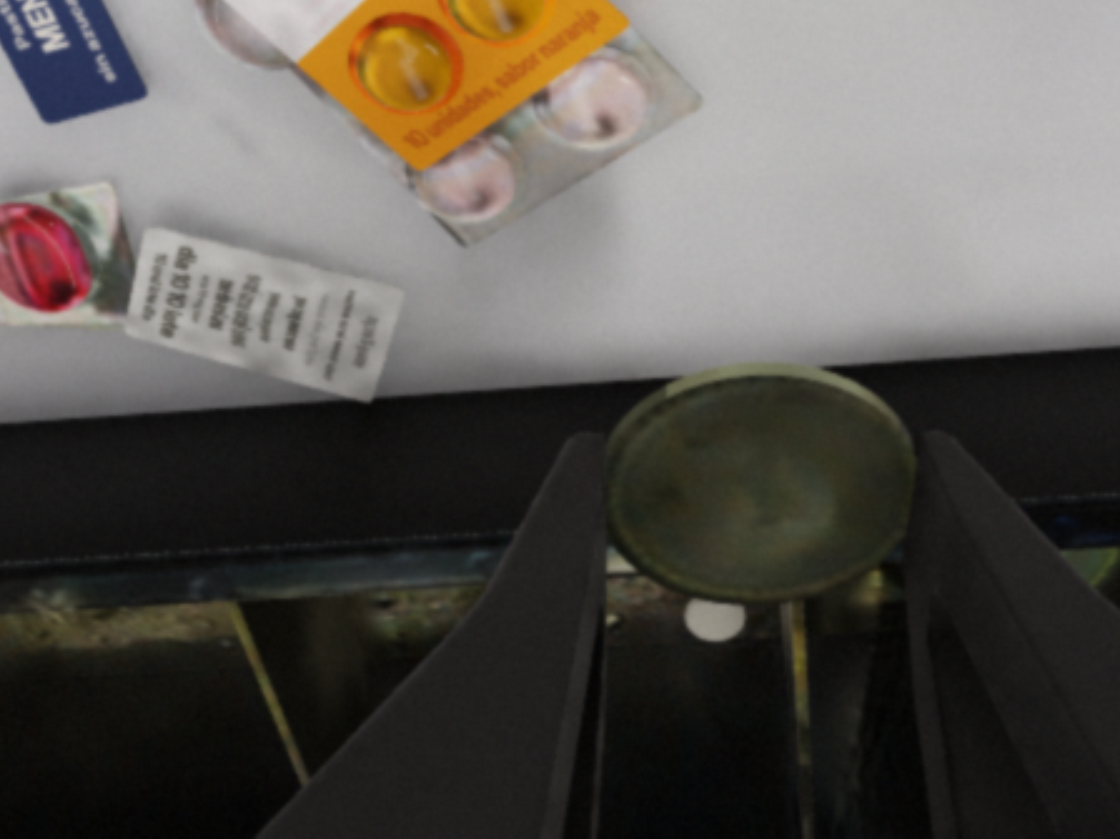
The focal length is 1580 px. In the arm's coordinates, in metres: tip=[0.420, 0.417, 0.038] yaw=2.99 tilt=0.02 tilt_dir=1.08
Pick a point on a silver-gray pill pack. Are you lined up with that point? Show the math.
Silver-gray pill pack: pixel (261, 311)
Spot straight below the gripper: (734, 167)
Error right in the image ≈ -0.060 m
Error up in the image ≈ -0.020 m
Image right, in the arm's axes = (cos(yaw), sin(yaw)) = (cos(2.99), sin(2.99)) = (-0.989, 0.151)
Image up, in the arm's axes = (-sin(yaw), cos(yaw)) = (-0.151, -0.989)
Move = error right · image right + error up · image up = -0.060 · (-0.989, 0.151) + (-0.020) · (-0.151, -0.989) = (0.062, 0.011) m
Target = tip + move = (0.420, 0.417) + (0.062, 0.011) = (0.482, 0.428) m
Distance to move = √(0.062² + 0.011²) = 0.063 m
Lined up (within 0.02 m)? 0.063 ≥ 0.02, so no
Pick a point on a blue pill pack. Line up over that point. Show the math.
Blue pill pack: pixel (46, 23)
Spot straight below the gripper: (734, 167)
Error right in the image ≈ -0.077 m
Error up in the image ≈ 0.021 m
Image right, in the arm's axes = (cos(yaw), sin(yaw)) = (cos(2.99), sin(2.99)) = (-0.989, 0.151)
Image up, in the arm's axes = (-sin(yaw), cos(yaw)) = (-0.151, -0.989)
Move = error right · image right + error up · image up = -0.077 · (-0.989, 0.151) + 0.021 · (-0.151, -0.989) = (0.073, -0.032) m
Target = tip + move = (0.420, 0.417) + (0.073, -0.032) = (0.493, 0.385) m
Distance to move = √(0.073² + (-0.032)²) = 0.080 m
Already lined up (within 0.02 m)? 0.080 ≥ 0.02, so no
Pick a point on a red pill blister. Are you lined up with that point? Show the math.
Red pill blister: pixel (51, 246)
Spot straight below the gripper: (734, 167)
Error right in the image ≈ -0.083 m
Error up in the image ≈ -0.008 m
Image right, in the arm's axes = (cos(yaw), sin(yaw)) = (cos(2.99), sin(2.99)) = (-0.989, 0.151)
Image up, in the arm's axes = (-sin(yaw), cos(yaw)) = (-0.151, -0.989)
Move = error right · image right + error up · image up = -0.083 · (-0.989, 0.151) + (-0.008) · (-0.151, -0.989) = (0.083, -0.005) m
Target = tip + move = (0.420, 0.417) + (0.083, -0.005) = (0.503, 0.412) m
Distance to move = √(0.083² + (-0.005)²) = 0.083 m
Lined up (within 0.02 m)? 0.083 ≥ 0.02, so no
